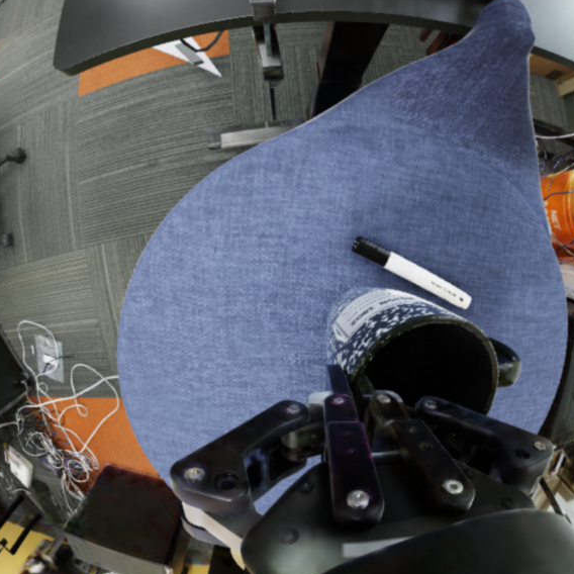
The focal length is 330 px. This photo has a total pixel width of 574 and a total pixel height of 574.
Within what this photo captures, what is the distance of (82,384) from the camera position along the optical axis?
1.15 metres

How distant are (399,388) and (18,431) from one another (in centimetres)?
189.7

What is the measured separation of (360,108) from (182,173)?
0.86m

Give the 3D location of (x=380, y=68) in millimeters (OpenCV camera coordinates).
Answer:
(317, -771, 935)

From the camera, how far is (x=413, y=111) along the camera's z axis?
0.913 ft

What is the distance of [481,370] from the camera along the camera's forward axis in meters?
0.16

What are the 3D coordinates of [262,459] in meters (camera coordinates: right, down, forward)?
(-0.008, 0.056, 0.096)

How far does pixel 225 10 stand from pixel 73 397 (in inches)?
57.41

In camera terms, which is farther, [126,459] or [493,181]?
[126,459]

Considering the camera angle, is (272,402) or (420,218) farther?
(272,402)

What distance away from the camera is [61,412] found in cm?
117.6

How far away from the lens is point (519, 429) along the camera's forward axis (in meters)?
0.09

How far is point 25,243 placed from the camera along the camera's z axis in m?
1.04

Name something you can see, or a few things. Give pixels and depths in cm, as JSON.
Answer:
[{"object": "white marker", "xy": [444, 290], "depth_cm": 30.6}]

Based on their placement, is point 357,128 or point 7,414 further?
point 7,414

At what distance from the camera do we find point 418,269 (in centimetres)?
30.3

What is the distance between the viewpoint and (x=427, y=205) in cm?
30.8

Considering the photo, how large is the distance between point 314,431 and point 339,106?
30.4 centimetres
